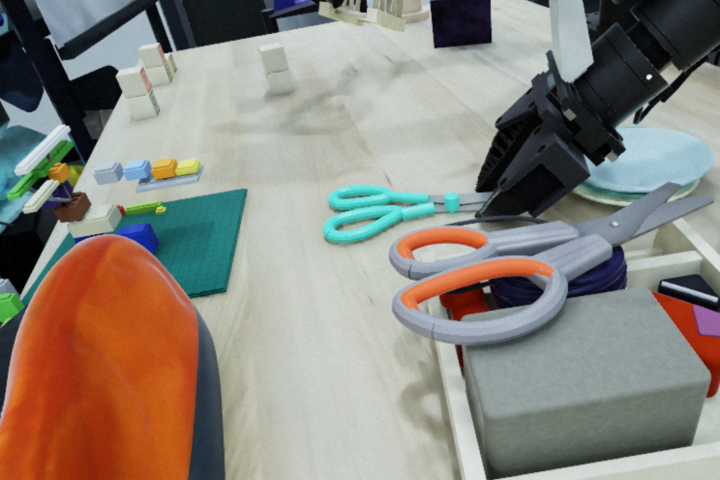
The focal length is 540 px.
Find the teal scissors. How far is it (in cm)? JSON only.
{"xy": [375, 200], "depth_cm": 47.2}
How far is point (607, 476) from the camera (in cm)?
21.3
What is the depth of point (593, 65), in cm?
36.9
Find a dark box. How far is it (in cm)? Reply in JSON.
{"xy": [466, 27], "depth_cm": 85.0}
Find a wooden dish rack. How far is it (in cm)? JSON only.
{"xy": [376, 17], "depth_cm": 69.7}
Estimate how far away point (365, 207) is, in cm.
47.7
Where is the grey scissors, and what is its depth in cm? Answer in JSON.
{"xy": [501, 250], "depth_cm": 27.8}
